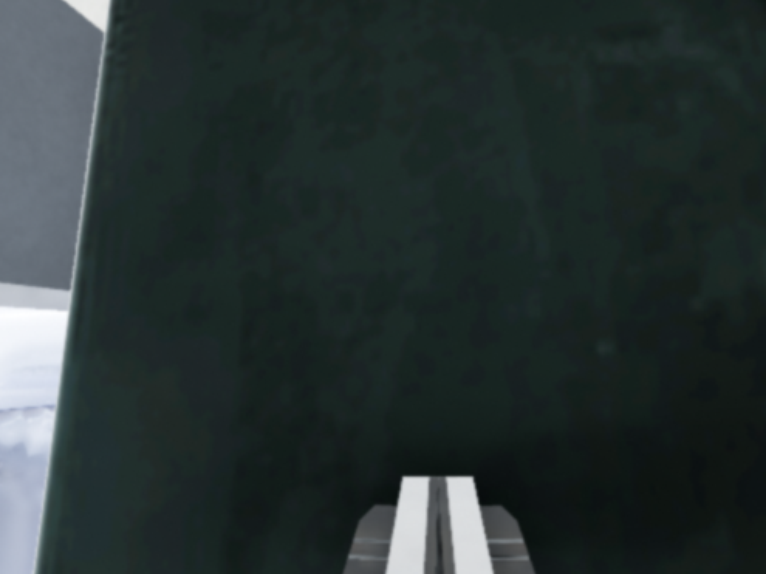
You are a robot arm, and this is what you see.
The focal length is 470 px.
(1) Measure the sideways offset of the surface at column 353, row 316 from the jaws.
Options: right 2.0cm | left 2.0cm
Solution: left 2.0cm
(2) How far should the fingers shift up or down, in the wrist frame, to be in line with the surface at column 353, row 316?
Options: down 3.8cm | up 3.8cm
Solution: up 3.8cm
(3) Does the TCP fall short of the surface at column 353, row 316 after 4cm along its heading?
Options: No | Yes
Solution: No
